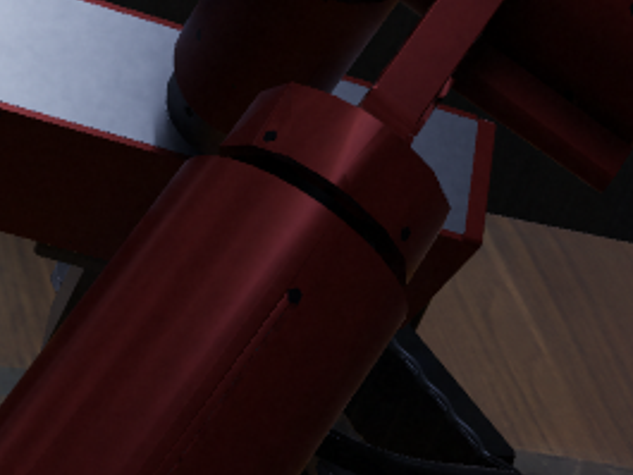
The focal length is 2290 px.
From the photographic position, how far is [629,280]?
114.4cm

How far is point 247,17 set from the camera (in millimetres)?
583

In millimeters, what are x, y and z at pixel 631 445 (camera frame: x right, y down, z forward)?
(137, 91, 999)

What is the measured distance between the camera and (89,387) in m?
0.47

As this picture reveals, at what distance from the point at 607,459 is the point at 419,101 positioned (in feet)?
1.65

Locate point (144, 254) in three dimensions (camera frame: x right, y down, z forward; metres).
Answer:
(-0.036, 0.003, 0.483)

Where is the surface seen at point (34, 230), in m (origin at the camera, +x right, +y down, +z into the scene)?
(-0.084, -0.002, 0.694)

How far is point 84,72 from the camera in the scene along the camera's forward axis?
64.5 cm

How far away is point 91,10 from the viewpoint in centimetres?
65.4

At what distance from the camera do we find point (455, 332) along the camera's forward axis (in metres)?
1.03

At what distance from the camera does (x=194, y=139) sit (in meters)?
0.64

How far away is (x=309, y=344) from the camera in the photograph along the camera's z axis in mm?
477

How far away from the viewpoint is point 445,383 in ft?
2.72
